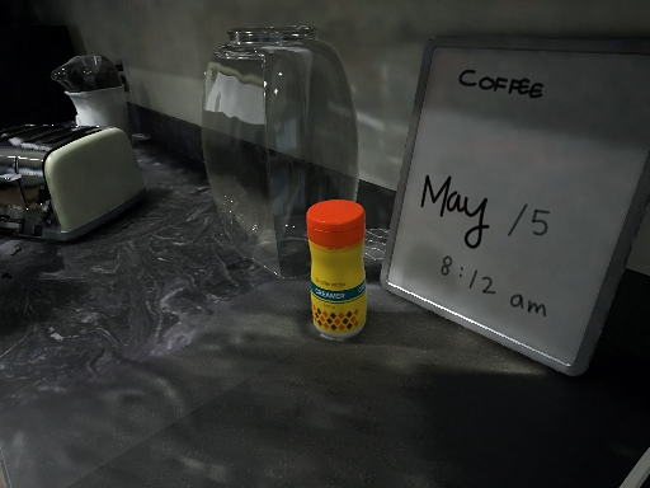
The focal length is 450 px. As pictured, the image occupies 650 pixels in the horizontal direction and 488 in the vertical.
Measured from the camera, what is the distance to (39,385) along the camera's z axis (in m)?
0.539

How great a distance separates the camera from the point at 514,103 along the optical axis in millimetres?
518

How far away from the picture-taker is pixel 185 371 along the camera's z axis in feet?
1.800

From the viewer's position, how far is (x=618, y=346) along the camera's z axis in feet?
1.802

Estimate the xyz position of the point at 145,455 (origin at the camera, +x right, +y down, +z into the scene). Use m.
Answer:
(-0.178, 0.210, 0.448)

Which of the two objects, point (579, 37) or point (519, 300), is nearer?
point (579, 37)

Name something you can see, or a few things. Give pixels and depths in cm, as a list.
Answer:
- small whiteboard [521, 239]: 53.2 cm
- clear container [285, 128]: 55.7 cm
- yellow bottle [335, 282]: 54.3 cm
- popcorn popper hood [81, 67]: 128.4 cm

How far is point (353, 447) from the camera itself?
1.461 ft

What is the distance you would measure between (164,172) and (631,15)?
42.02 inches

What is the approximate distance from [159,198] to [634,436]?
3.154ft

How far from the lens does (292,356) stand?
22.20 inches

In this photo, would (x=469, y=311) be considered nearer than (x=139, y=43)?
Yes

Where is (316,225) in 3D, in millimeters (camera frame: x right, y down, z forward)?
(-9, -21, 514)

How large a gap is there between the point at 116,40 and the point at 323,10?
1.037m

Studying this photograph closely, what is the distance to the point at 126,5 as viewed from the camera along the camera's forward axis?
51.84 inches

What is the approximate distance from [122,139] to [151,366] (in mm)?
595

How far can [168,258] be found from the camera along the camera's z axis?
0.797 meters

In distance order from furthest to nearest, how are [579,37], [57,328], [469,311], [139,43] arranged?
[139,43] → [57,328] → [469,311] → [579,37]
